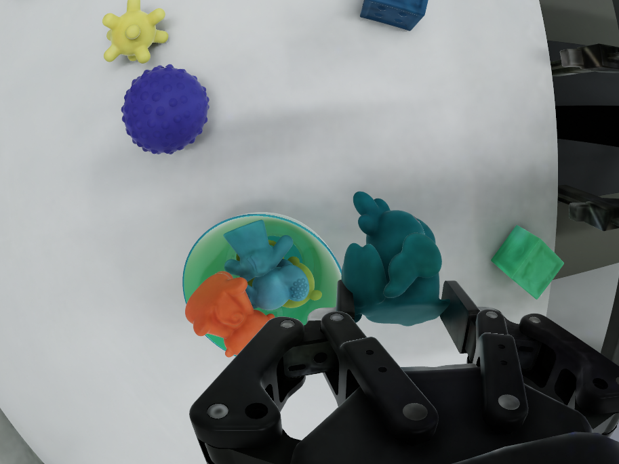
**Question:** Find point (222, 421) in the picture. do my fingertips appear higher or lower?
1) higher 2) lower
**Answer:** 1

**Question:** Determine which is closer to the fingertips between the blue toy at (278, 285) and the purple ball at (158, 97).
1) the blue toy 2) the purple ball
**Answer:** 1

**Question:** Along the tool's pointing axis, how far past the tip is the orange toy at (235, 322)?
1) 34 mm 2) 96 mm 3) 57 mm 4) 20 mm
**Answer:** 2

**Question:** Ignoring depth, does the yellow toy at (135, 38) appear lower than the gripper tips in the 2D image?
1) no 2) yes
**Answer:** 1

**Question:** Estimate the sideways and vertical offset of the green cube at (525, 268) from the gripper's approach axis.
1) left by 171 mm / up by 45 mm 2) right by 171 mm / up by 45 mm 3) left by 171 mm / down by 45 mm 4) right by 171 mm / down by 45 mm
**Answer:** 4

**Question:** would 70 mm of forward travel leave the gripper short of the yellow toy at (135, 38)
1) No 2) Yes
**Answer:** 2

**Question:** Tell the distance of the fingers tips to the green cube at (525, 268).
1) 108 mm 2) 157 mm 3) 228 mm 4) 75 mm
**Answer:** 3

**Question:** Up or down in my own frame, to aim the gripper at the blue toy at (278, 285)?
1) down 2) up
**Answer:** 1

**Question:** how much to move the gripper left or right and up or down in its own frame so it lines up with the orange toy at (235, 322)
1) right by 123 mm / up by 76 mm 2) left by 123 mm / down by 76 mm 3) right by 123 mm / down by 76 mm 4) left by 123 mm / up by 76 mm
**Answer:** 2

